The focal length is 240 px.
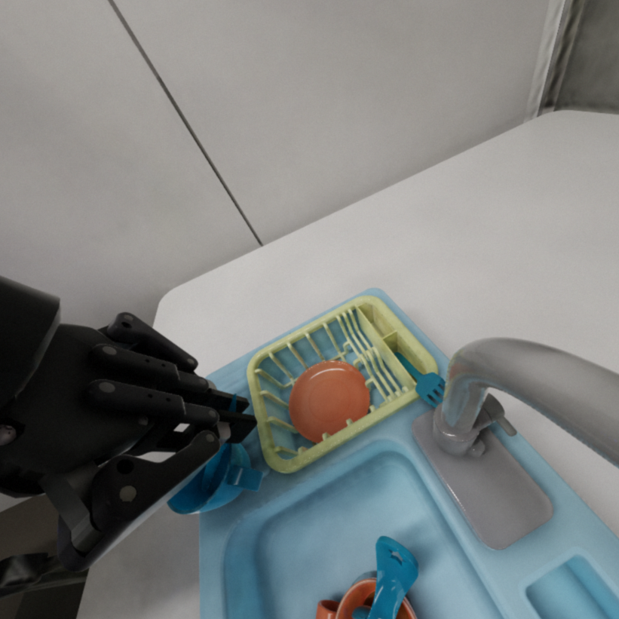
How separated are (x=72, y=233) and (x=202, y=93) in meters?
0.41

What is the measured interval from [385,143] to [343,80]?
16.5 cm

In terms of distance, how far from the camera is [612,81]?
505 mm

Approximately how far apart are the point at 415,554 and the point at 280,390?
0.21m

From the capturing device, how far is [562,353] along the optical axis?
0.183ft

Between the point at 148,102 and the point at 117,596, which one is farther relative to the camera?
the point at 148,102

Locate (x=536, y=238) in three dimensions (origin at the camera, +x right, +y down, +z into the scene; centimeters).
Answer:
(39.6, -12.0, 38.2)

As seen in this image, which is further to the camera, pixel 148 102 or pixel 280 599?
pixel 148 102

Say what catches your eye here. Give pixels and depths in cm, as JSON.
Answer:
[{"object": "yellow-green dish rack", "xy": [382, 330], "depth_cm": 30.6}, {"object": "blue toy fork", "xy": [433, 381], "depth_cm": 19.5}, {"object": "blue utensil", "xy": [381, 615], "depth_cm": 15.3}]

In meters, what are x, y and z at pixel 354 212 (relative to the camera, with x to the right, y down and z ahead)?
(0.134, -0.259, 0.652)

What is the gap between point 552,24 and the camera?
1.683ft

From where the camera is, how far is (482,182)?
0.53 m

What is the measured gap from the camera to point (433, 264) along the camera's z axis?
1.418 feet

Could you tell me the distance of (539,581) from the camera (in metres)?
0.14

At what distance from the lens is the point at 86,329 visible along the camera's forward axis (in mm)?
145

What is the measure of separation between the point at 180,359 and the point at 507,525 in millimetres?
231

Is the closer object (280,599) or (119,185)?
(280,599)

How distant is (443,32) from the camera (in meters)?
0.49
